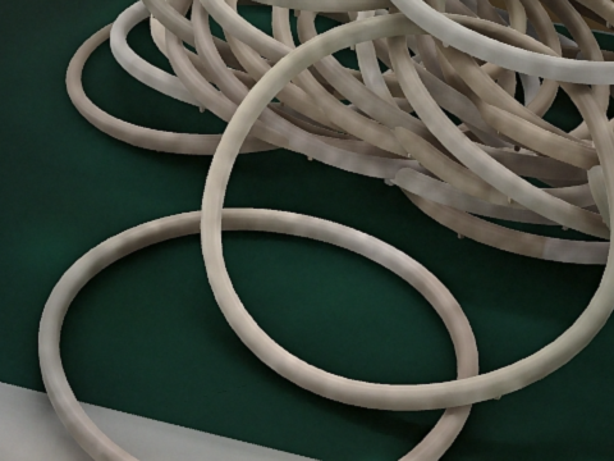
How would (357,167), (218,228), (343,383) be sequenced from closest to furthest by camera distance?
(343,383) → (218,228) → (357,167)

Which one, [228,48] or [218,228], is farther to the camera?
[228,48]

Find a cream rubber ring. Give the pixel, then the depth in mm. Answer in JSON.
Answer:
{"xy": [232, 136], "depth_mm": 436}

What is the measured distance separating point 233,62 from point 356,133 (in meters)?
0.061

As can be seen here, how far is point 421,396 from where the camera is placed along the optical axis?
387mm

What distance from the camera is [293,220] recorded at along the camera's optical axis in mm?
461

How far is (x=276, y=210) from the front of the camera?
0.465m

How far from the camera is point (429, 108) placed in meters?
0.441

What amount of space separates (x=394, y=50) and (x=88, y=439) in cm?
17.5

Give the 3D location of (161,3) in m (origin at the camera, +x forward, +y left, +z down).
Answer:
(0.503, 0.056, -0.088)

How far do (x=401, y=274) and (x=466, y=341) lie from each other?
4.3 centimetres

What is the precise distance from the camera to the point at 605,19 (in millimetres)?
543

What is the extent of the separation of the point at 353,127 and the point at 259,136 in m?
0.036

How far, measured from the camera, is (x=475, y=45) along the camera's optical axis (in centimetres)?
43.2

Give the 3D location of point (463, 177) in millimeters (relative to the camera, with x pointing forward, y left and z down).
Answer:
(443, -53, -18)

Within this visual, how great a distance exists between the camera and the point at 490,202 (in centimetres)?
45.4

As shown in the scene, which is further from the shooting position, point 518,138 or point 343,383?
point 518,138

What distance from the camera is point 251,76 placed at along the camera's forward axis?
47.9cm
